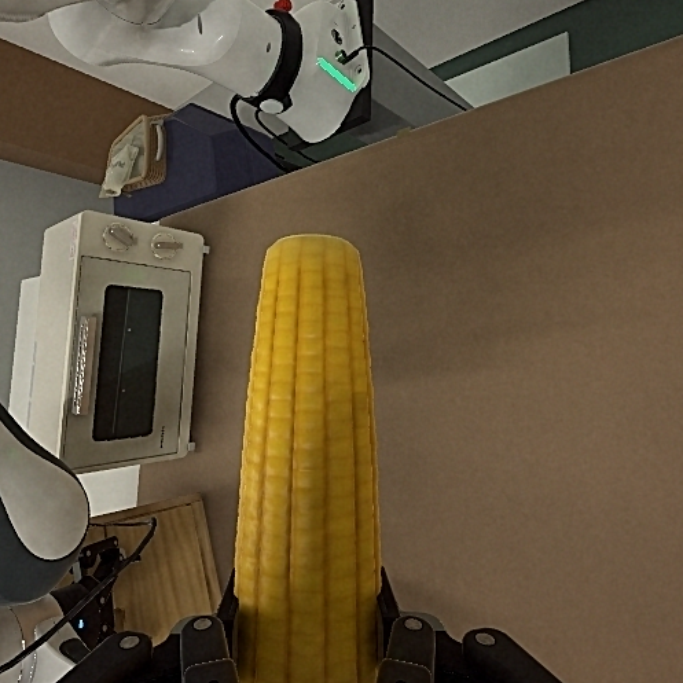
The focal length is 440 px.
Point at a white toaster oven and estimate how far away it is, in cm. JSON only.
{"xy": [136, 294], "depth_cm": 65.9}
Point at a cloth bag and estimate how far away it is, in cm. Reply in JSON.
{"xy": [114, 175], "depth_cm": 138.5}
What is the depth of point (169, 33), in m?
0.55
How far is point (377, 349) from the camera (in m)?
0.47
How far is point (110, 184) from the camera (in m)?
1.47
